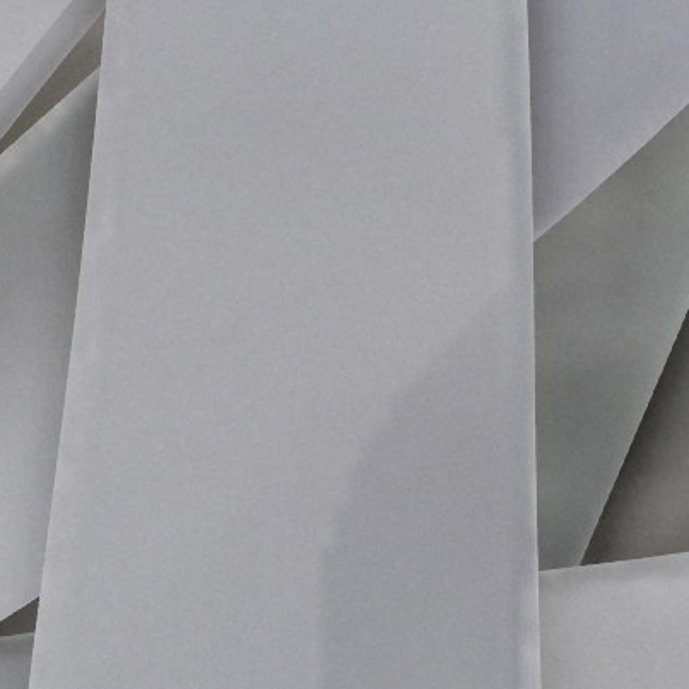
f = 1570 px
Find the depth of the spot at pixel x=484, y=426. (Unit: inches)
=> 3.5 inches
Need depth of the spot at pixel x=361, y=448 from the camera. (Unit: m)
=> 0.088 meters
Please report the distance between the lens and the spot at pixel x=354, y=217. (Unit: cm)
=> 9.5 centimeters
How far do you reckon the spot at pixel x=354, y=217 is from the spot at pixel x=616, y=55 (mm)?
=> 31 millimeters
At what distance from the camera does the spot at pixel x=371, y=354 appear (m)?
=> 0.091 meters
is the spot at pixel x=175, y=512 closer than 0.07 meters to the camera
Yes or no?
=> no
